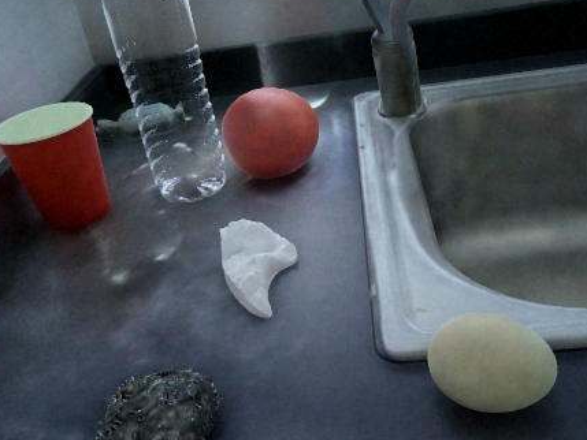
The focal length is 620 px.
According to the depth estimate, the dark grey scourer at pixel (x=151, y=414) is 27.6 centimetres from the camera.
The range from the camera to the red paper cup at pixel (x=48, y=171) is 46.0 centimetres.
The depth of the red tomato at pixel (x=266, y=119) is 47.9 centimetres.
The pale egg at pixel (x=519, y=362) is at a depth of 25.9 centimetres.
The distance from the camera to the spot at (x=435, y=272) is 37.4 centimetres.
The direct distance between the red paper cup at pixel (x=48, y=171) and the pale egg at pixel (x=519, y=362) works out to 35.5 centimetres.
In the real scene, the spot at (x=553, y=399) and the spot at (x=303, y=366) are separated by 12.2 centimetres, point to point.
